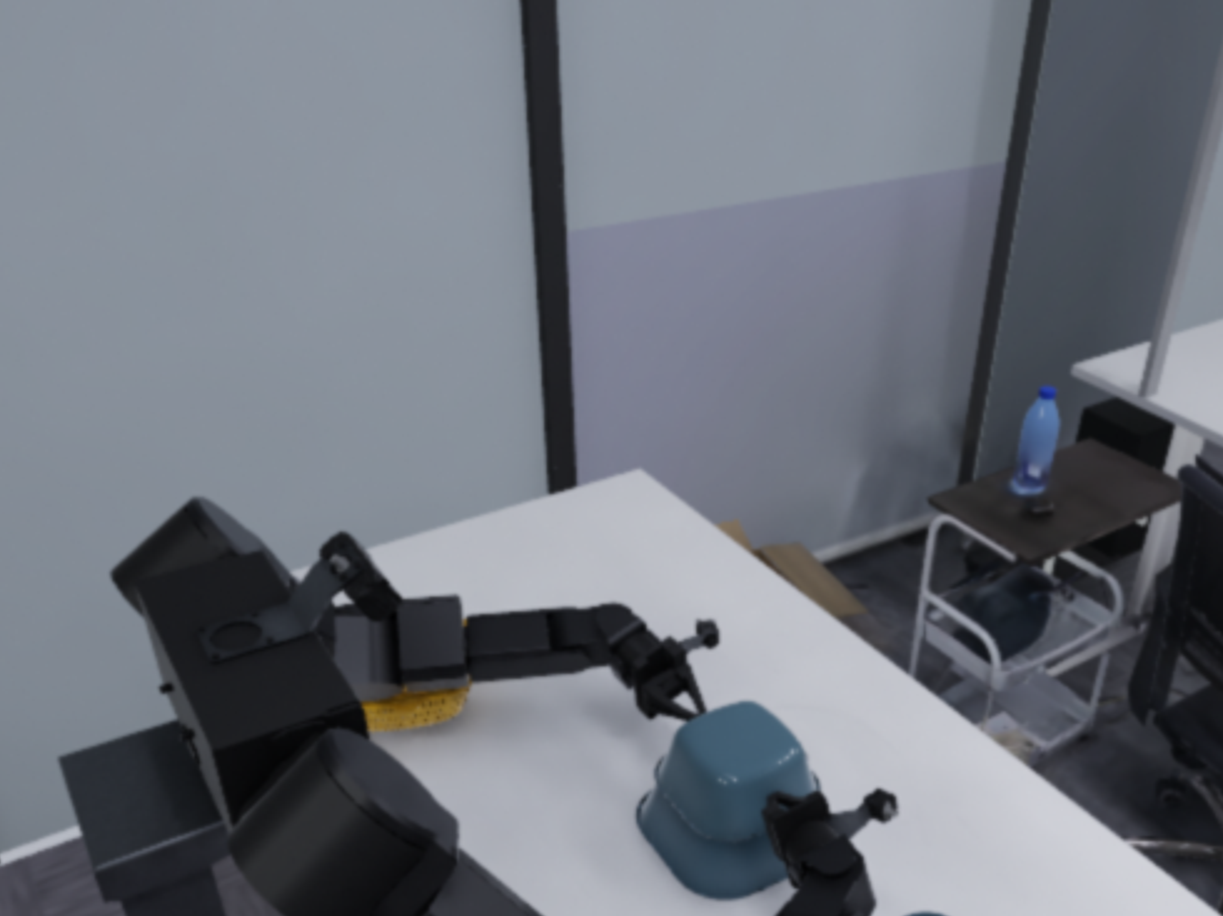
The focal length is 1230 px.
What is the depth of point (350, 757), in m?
0.883
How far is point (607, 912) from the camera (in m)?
1.401
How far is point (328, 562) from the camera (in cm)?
103.8
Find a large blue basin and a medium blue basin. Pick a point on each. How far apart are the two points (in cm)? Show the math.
Large blue basin: at (755, 864), depth ≈ 142.7 cm
Medium blue basin: at (755, 752), depth ≈ 141.8 cm
Offset in the image plane ≈ 13.2 cm
Depth offset = 142.7 − 141.8 = 0.9 cm
Distance = √(offset in the image plane² + depth offset²) = √(13.2² + 0.9²) = 13.2 cm
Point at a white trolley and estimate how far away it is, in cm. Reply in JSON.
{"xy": [1076, 487], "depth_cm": 254.4}
